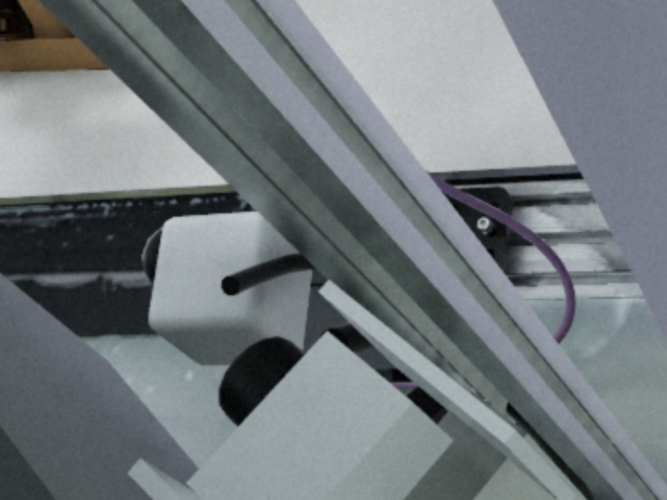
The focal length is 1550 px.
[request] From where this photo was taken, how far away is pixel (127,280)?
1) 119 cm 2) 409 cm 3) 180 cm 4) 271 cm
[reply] 1
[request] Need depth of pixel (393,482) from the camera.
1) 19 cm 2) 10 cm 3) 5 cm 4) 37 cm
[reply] 4
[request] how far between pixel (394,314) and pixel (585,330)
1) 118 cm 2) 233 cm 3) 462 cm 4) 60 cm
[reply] 4
